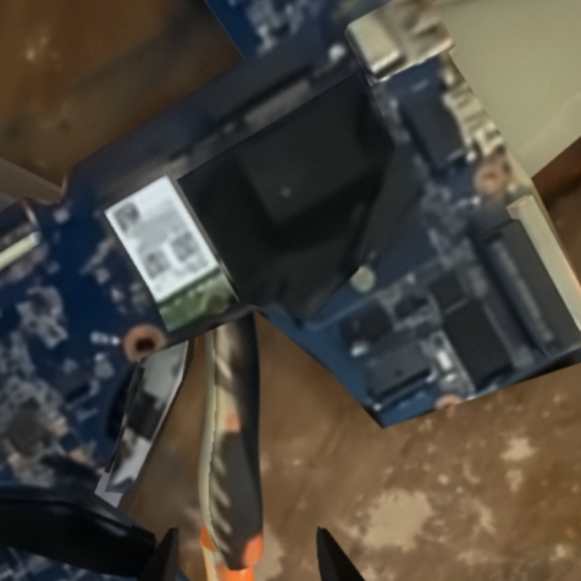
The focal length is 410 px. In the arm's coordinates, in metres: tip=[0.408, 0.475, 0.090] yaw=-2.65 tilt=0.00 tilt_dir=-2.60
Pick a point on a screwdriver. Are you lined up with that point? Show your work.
Screwdriver: at (217, 475)
Going straight down, the gripper lands at: (245, 490)
Offset right in the image ≈ -0.006 m
Offset up in the image ≈ 0.003 m
Image right, in the arm's axes = (cos(yaw), sin(yaw)) = (cos(-2.65), sin(-2.65)) = (-0.882, -0.472)
Image up, in the arm's axes = (-sin(yaw), cos(yaw)) = (0.472, -0.882)
Move = offset right × image right + offset up × image up = -0.006 × (-0.882, -0.472) + 0.003 × (0.472, -0.882) = (0.007, 0.000) m
Target = tip + move = (0.408, 0.475) + (0.007, 0.000) = (0.415, 0.475) m
Distance to move = √(0.007² + 0.000²) = 0.007 m
Lined up (within 0.02 m)? 0.007 < 0.02, so yes
